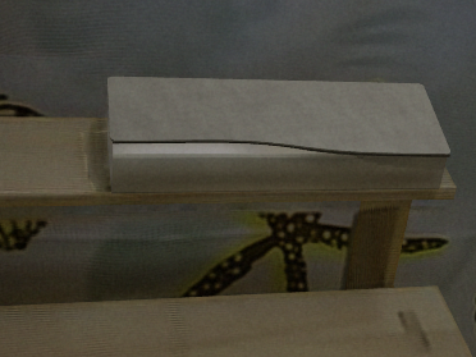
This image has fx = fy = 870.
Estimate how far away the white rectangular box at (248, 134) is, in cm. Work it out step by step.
Real span ≈ 15.9 cm
Edges: (107, 134), (443, 134)
Span in the image = 443 - 107 = 336 px
Depth = focal length · real span / span in the image = 870 · 15.9 / 336 = 41.2 cm
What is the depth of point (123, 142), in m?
0.379
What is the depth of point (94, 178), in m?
0.395
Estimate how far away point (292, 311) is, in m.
0.426
